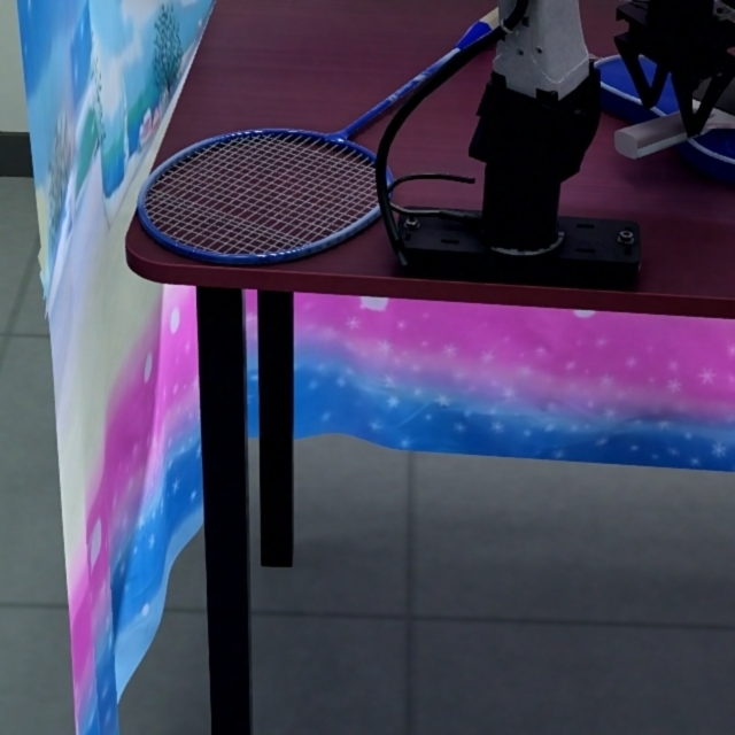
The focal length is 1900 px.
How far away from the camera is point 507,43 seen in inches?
57.29

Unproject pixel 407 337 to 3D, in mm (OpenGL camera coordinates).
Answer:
(48, 37, -2301)

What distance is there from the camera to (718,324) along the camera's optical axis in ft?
7.397

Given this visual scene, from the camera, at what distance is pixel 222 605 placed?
72.24 inches

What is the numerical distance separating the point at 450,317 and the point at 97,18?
2.687 ft

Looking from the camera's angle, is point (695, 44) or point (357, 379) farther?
point (357, 379)

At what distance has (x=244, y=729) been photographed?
192.7 centimetres

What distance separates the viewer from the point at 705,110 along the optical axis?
165.7 cm

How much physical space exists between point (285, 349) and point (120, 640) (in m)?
0.409

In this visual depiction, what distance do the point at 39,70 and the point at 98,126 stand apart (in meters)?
0.279

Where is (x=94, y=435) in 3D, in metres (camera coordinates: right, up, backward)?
(-0.241, -0.060, -1.678)

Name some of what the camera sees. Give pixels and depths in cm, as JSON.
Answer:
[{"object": "badminton racket", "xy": [338, 137], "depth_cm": 172.9}]

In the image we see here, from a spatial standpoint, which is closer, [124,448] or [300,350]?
[124,448]

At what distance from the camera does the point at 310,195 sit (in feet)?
5.410

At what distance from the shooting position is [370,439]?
2407 millimetres

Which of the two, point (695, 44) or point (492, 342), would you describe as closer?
point (695, 44)

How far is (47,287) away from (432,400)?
102.8cm

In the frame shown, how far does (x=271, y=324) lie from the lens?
218.5 centimetres
